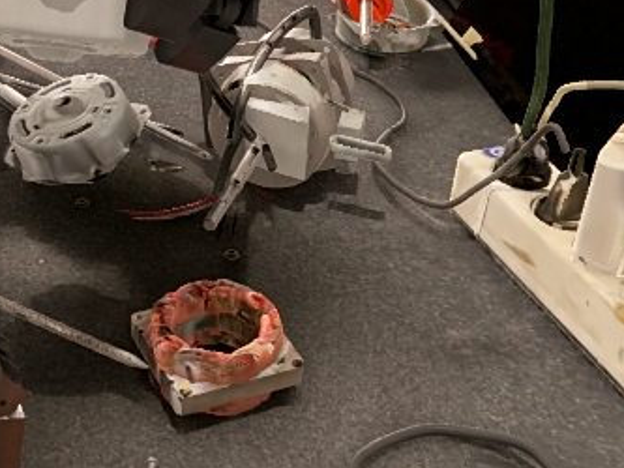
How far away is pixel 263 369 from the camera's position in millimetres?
596

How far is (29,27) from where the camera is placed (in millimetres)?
472

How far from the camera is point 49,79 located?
847mm

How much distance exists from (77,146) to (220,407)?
22.0 cm

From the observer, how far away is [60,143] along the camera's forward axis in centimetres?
73.4

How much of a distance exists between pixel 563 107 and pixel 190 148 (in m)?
0.264

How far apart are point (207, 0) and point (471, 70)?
1.609 feet

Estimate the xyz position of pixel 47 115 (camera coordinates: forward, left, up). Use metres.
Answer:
(0.755, 0.163, 0.073)

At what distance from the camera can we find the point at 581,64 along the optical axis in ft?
2.727

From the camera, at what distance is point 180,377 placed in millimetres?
587

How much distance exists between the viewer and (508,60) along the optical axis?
905 millimetres

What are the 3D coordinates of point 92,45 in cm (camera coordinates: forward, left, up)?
(49.2, 8.8, 7.5)

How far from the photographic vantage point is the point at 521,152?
71.1cm

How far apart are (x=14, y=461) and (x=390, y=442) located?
0.190 m
